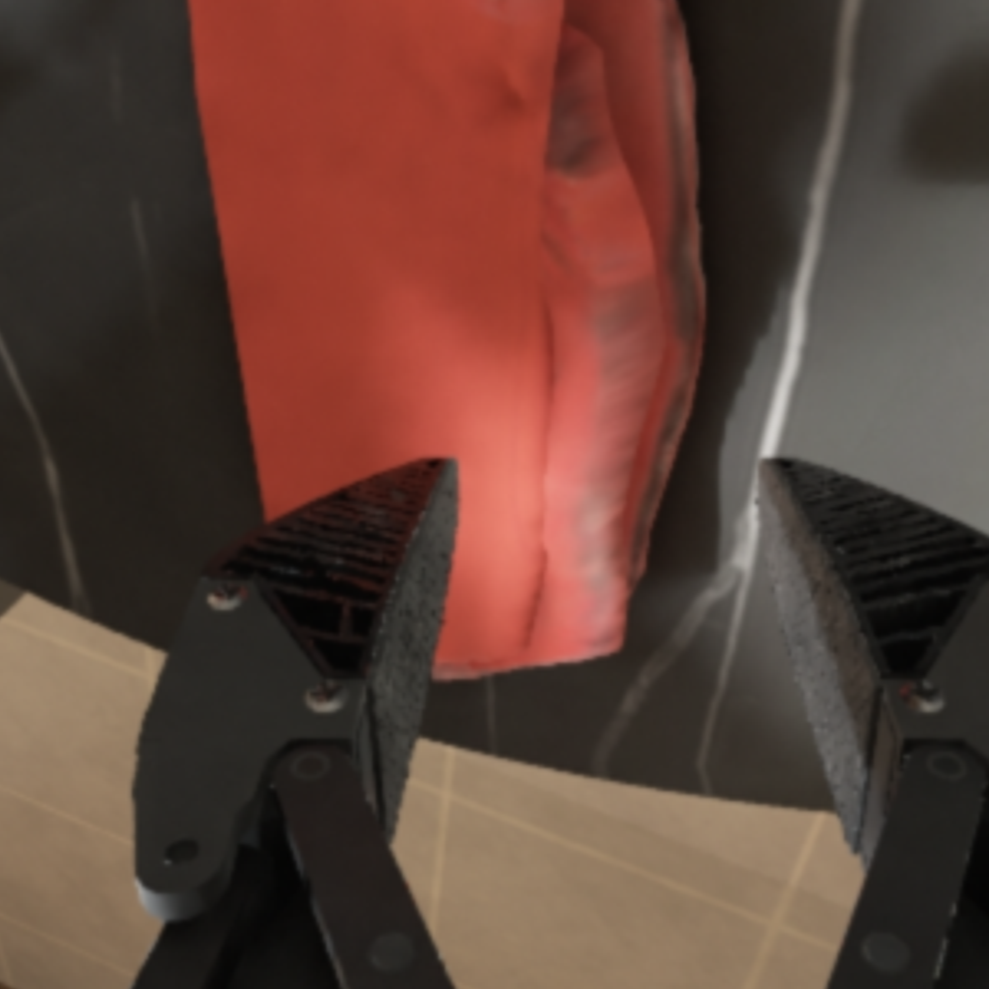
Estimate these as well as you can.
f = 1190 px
The forward distance from the fingertips along the approach axis to the coral shorts located at 374,173 is 0.09 m.
Distance from the claw tips to point 782,779 is estimated at 0.22 m.
The left/right displacement of the coral shorts located at 374,173 relative to the tool tip is 0.05 m to the left.
In the eye-in-hand camera, the up/down gap between the gripper's aim and the coral shorts located at 374,173 is 0.03 m up.
